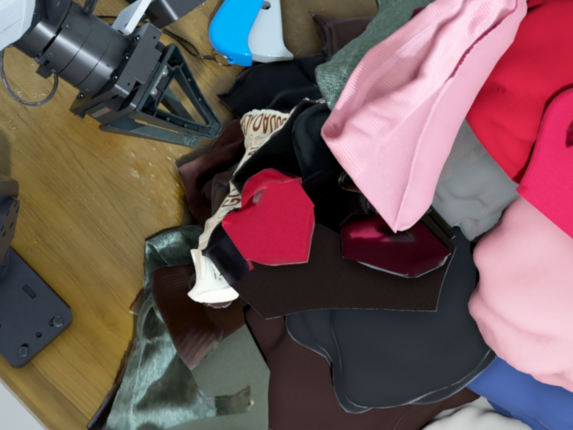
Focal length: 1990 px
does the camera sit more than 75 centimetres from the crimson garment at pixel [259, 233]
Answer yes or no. yes
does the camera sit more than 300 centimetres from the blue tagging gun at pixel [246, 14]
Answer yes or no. no
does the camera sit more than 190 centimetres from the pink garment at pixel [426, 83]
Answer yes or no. no
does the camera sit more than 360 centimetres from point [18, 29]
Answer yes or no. no
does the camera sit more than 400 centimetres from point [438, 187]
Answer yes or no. no
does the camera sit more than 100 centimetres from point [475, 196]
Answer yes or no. yes
